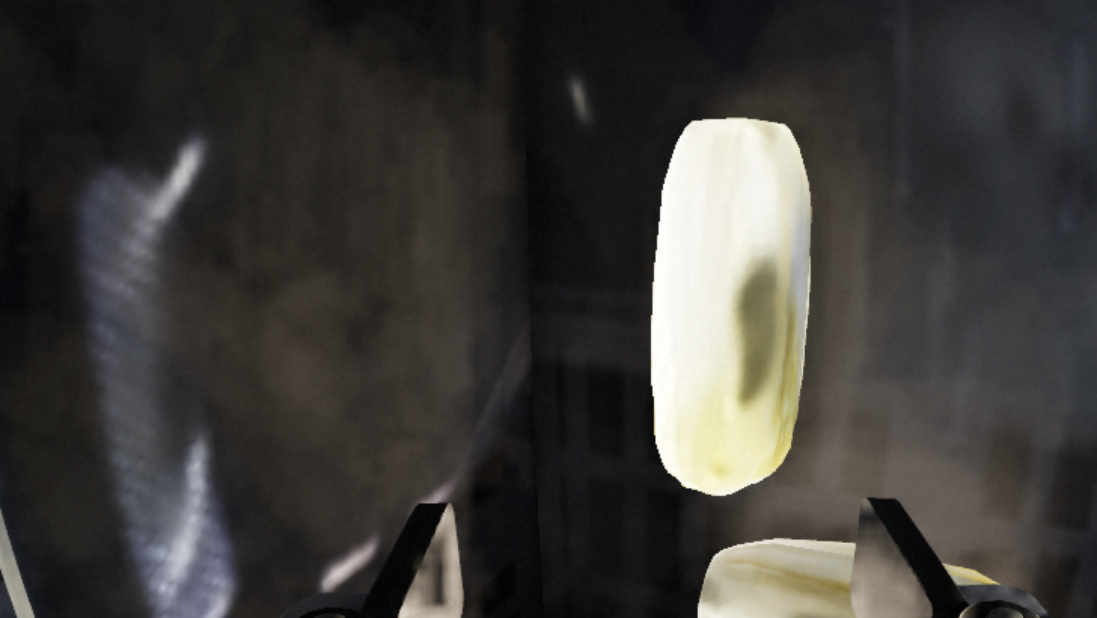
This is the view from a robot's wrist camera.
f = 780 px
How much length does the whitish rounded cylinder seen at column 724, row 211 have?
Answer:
I'd put the whitish rounded cylinder seen at column 724, row 211 at 11.0 cm.
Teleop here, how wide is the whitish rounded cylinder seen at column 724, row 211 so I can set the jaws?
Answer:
I'd put it at 4.8 cm.
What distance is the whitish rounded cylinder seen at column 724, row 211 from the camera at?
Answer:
Maybe 20.8 cm.
